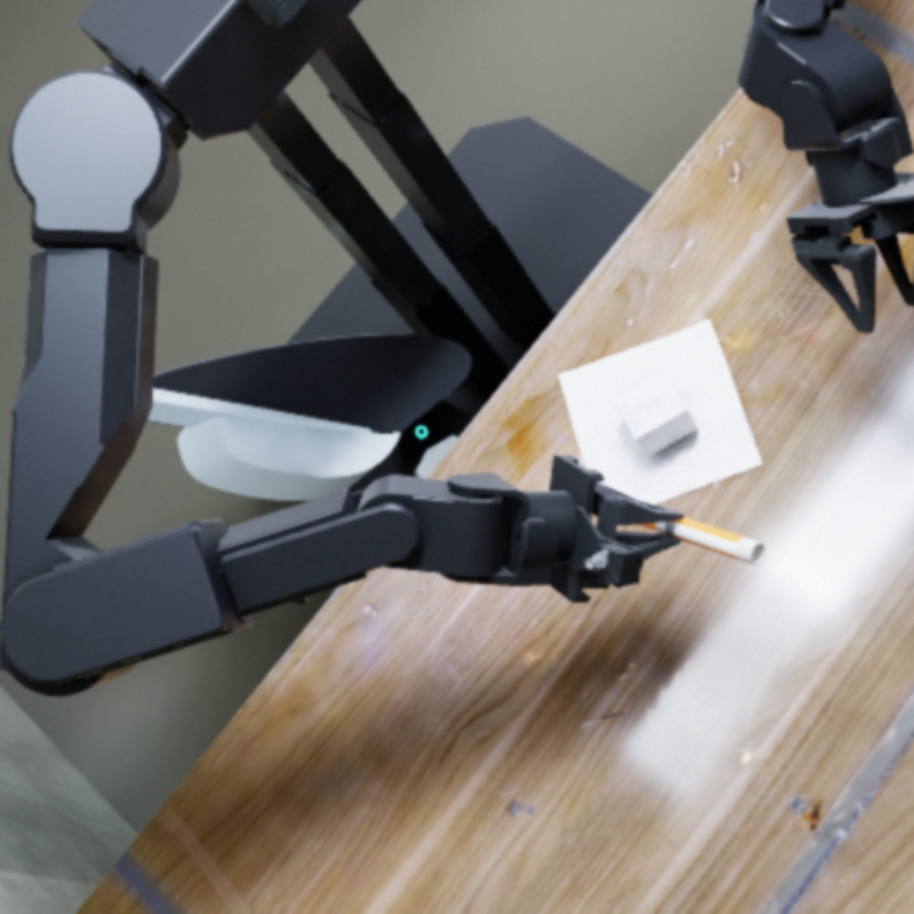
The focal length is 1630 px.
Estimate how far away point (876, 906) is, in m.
1.254
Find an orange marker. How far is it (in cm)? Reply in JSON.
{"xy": [709, 542], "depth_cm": 126.2}
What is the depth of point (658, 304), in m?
1.512
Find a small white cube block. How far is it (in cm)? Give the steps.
Pixel: (658, 400)
Endpoints: (636, 380), (672, 443)
Apparent size = sqrt((672 - 636)^2 + (443 - 380)^2) = 73 px
True size: about 6.7 cm
Distance = focal length * true size / apparent size = 1630 * 6.7 / 73 = 149.6 cm
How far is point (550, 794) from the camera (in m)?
1.372
